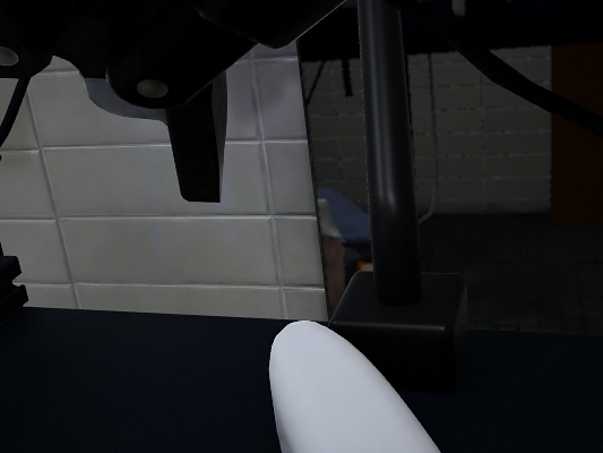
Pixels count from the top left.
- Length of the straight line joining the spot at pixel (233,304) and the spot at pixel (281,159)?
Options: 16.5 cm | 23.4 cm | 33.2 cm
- 16.5 cm
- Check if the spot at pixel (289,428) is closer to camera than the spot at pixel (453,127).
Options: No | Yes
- Yes
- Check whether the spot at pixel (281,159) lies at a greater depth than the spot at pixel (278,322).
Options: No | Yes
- Yes
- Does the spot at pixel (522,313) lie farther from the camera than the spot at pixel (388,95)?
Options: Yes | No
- Yes
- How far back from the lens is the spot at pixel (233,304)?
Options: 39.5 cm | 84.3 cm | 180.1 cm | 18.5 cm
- 84.3 cm
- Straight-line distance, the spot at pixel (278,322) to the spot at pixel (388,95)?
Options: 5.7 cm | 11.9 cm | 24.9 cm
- 11.9 cm
